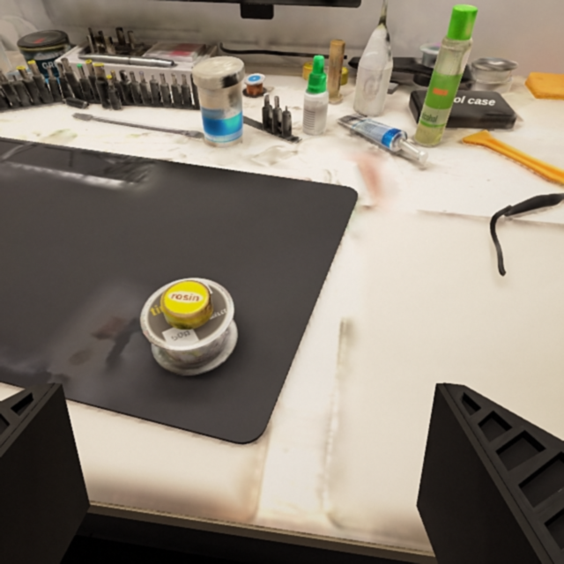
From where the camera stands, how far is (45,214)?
1.222 ft

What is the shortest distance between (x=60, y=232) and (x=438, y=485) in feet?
1.210

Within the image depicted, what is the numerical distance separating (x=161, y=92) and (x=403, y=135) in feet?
0.980

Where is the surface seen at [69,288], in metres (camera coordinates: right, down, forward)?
(-0.160, 0.005, 0.311)

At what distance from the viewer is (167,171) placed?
0.420 m

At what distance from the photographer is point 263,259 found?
0.331 meters

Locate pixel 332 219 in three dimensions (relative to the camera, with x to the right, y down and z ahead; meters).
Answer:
(0.045, -0.055, 0.365)

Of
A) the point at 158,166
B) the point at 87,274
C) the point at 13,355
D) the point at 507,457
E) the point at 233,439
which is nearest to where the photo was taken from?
the point at 507,457

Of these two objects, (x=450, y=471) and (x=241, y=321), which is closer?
(x=450, y=471)

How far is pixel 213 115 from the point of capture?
0.430 m

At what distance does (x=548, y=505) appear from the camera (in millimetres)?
46

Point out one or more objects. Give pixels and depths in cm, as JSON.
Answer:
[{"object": "green alcohol bottle", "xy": [454, 63], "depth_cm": 39.7}, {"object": "solder wire spool", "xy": [180, 357], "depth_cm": 25.9}, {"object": "tan cylinder", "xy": [334, 55], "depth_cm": 49.8}, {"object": "jar", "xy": [215, 112], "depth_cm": 42.7}]

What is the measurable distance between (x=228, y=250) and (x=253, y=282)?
42 mm

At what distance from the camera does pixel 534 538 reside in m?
0.042

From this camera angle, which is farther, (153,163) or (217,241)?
(153,163)

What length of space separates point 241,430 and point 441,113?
0.377 meters

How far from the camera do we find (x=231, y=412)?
24.3 centimetres

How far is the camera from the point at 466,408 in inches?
2.48
